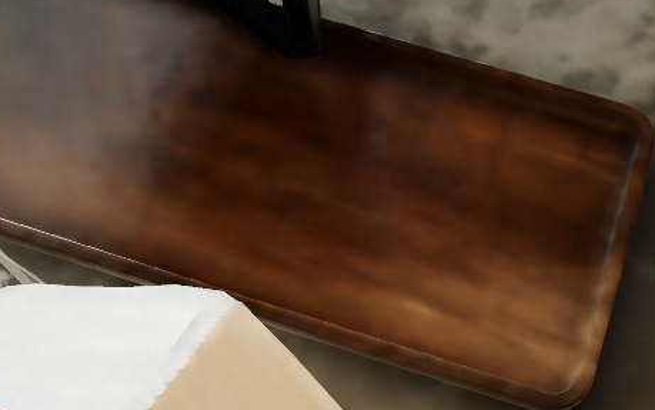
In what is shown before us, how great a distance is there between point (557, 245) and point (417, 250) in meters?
0.044

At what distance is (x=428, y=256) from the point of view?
17.18 inches

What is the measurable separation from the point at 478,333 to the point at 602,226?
0.057 m

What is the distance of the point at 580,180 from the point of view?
0.455 metres

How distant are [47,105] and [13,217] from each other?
0.147 ft

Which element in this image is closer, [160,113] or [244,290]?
[244,290]

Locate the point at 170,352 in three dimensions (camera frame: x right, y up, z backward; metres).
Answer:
(-0.028, -0.026, -0.249)

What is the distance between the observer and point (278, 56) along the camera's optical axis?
0.479 meters

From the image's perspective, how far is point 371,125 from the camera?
0.464 metres

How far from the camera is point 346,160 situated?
456mm

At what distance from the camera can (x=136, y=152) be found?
0.454m

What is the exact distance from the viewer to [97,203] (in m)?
0.442

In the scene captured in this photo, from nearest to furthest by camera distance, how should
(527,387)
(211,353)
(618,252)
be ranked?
(211,353) → (527,387) → (618,252)

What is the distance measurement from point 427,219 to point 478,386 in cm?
6.3

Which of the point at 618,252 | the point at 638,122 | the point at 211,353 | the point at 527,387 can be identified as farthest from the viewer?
the point at 638,122

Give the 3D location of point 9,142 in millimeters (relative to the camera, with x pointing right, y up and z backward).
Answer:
(-102, 20, -454)

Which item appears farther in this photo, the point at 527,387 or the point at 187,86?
the point at 187,86

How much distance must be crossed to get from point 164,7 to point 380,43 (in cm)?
7.6

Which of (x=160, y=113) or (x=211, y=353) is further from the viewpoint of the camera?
(x=160, y=113)

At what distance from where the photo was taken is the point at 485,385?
40.4cm

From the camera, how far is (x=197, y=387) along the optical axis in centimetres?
24.8

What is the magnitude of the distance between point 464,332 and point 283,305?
5.5cm

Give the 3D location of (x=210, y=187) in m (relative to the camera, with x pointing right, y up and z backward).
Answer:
(-0.037, 0.005, -0.447)
